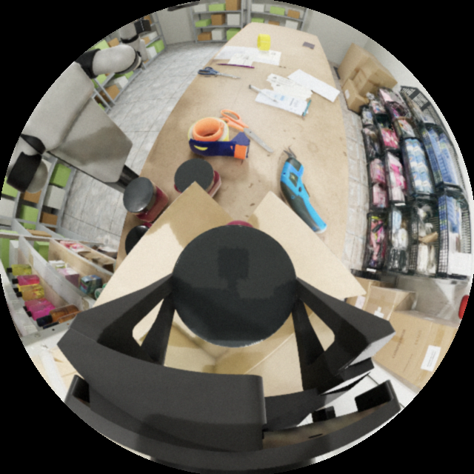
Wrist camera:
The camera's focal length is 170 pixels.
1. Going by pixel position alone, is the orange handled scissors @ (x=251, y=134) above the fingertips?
yes
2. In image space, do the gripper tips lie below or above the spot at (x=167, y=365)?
above
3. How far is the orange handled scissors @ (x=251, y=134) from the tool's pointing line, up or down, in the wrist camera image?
15.7 centimetres up
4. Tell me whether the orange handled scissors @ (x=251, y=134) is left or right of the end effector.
right
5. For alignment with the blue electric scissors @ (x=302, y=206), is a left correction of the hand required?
no
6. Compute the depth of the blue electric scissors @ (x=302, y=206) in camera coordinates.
roughly 34.2 centimetres
